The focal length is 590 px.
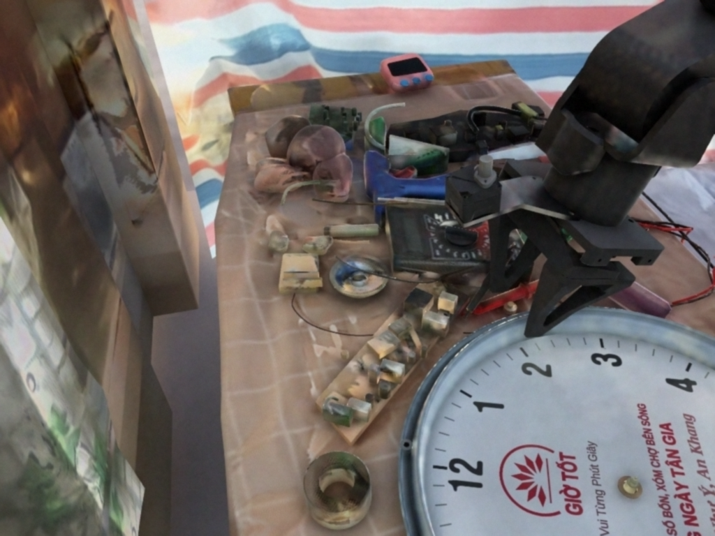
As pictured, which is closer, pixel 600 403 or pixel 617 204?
pixel 617 204

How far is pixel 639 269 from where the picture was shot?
53.1cm

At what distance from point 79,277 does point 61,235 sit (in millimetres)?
56

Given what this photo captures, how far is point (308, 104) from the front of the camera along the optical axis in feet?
2.58

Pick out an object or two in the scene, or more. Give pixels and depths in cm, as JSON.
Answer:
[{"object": "long brown circuit board", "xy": [389, 354], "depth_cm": 46.1}, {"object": "cream rectangular block", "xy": [295, 275], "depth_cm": 51.9}, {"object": "green white wedge", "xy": [420, 156], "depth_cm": 63.3}, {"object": "pink digital timer", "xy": [396, 72], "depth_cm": 78.5}, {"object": "tape roll", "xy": [344, 465], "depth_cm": 37.5}]

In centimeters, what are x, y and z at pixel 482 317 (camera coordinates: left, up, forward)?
(-10.6, -4.1, 49.5)

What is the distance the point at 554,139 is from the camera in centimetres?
37.2

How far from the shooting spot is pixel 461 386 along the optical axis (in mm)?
426

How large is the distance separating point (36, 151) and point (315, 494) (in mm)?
446

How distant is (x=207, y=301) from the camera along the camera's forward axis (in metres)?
1.18

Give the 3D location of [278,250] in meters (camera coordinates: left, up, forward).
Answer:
(0.075, 0.017, 0.558)

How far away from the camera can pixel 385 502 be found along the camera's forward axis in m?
0.38

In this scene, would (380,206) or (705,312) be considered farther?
(380,206)

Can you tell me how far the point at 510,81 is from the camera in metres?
0.81

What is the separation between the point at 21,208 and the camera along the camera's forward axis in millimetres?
524

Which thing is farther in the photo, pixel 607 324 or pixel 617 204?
pixel 607 324

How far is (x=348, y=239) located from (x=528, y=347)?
8.16 inches

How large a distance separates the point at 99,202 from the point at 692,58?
2.755 ft
